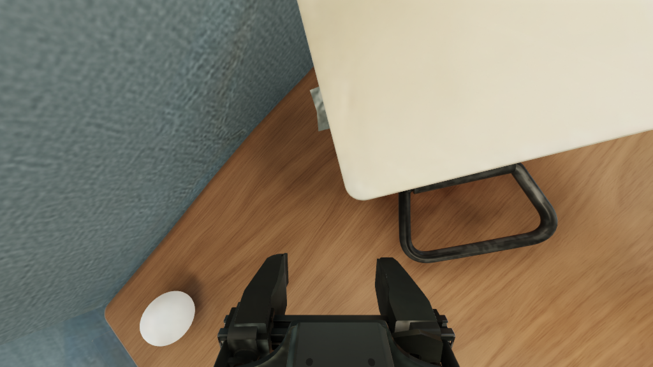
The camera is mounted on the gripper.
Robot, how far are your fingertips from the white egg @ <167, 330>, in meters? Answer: 0.175 m, roughly.
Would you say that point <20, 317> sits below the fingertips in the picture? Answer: Yes.
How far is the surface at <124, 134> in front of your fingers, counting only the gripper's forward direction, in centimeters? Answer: The surface at <124, 134>: 4.5 cm.
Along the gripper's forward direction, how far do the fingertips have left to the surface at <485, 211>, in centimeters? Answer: Roughly 6.0 cm ahead of the tips.
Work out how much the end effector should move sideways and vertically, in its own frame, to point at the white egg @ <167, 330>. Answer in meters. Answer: Shift 0.143 m left and 0.097 m down.
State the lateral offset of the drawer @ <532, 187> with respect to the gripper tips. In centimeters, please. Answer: Should be 12.9 cm right.
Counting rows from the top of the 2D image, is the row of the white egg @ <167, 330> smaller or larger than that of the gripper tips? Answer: The row number is larger for the white egg @ <167, 330>.
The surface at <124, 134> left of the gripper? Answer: Yes
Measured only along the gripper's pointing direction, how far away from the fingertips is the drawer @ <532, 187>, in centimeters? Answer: Around 2.7 cm to go.
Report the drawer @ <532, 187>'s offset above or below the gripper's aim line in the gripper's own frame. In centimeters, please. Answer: Move 4.1 cm up.
